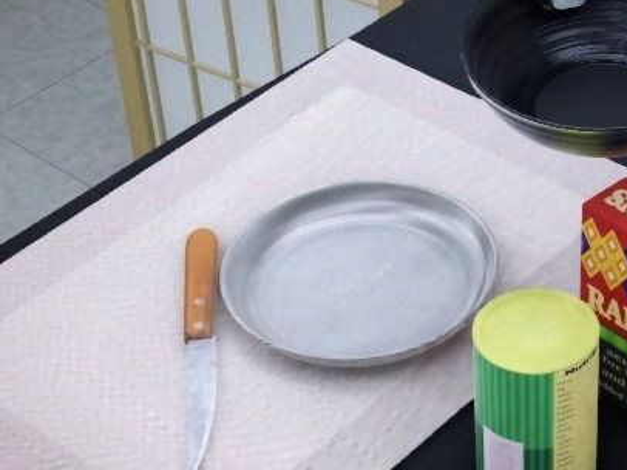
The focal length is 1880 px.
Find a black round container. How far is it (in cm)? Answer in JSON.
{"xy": [556, 68], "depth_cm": 96.6}
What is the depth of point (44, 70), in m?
2.744
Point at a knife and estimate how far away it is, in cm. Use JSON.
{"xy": [201, 328], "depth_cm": 108.8}
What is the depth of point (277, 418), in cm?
104.2
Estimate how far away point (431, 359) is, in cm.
107.6
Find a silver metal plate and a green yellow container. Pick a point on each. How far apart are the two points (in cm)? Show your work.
Silver metal plate: at (431, 258), depth ≈ 114.6 cm
Green yellow container: at (535, 337), depth ≈ 94.5 cm
Gap in the image plane ≈ 6.5 cm
Depth gap = 114.6 - 94.5 = 20.1 cm
Distance = √(gap in the image plane² + depth gap²) = √(6.5² + 20.1²) = 21.1 cm
